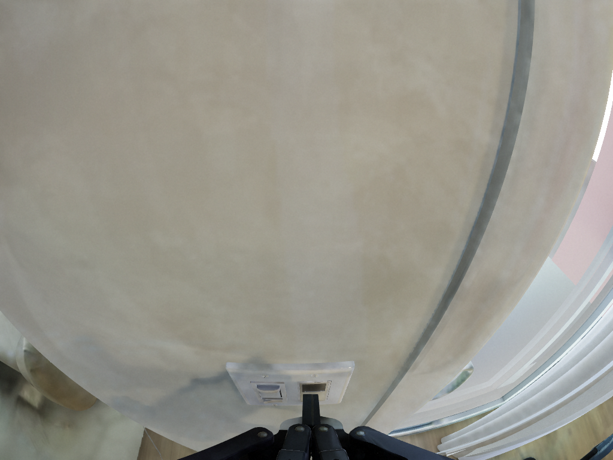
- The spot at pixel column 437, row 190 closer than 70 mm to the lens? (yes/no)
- no
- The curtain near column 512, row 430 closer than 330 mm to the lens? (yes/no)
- no
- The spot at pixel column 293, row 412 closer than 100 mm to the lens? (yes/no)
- no
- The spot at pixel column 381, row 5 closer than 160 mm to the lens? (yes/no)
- yes
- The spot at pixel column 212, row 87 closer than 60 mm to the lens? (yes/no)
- no
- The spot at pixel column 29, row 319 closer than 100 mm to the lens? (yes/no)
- no
